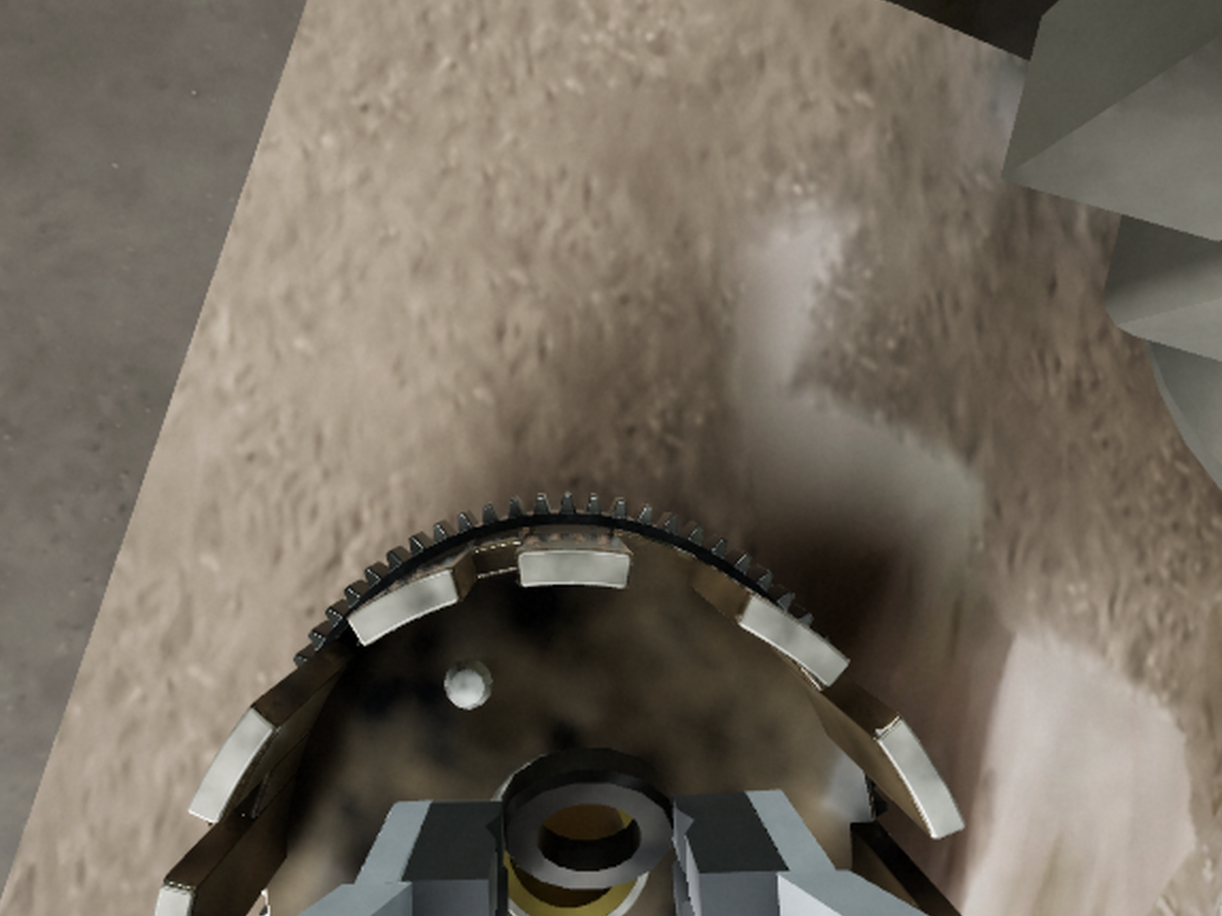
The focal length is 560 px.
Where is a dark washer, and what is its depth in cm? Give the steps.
Position in the image: (585, 783)
Opposite edges: (504, 818), (673, 818)
Apparent size = 673 - 504 = 169 px
Real size ~ 2.2 cm
Distance from the camera = focal length * real size / apparent size = 560 * 2.2 / 169 = 7.3 cm
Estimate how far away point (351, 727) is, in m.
0.099
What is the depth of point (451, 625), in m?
0.100
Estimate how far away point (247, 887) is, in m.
0.085
